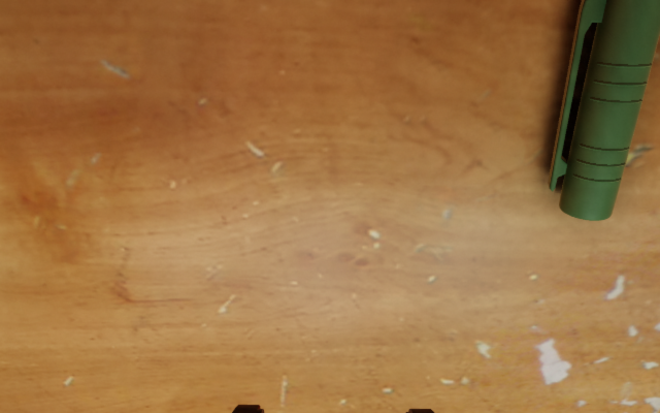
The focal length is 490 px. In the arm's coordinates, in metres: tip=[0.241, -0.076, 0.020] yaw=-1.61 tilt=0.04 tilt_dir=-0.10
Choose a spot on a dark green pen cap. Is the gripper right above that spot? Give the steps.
Dark green pen cap: pixel (587, 188)
Where the gripper would land: (333, 272)
Gap right in the picture ≈ 0.063 m
Gap up in the picture ≈ 0.035 m
Picture right, in the arm's axes = (cos(yaw), sin(yaw)) = (cos(-1.61), sin(-1.61)) = (-0.039, -0.999)
Picture up, in the arm's axes = (-sin(yaw), cos(yaw)) = (0.999, -0.039)
Move = gap right × picture right + gap up × picture up = 0.063 × (-0.039, -0.999) + 0.035 × (0.999, -0.039) = (0.033, -0.064) m
Target = tip + move = (0.241, -0.076) + (0.033, -0.064) = (0.274, -0.140) m
Distance to move = √(0.033² + (-0.064)²) = 0.072 m
Lined up (within 0.02 m)? 0.072 ≥ 0.02, so no
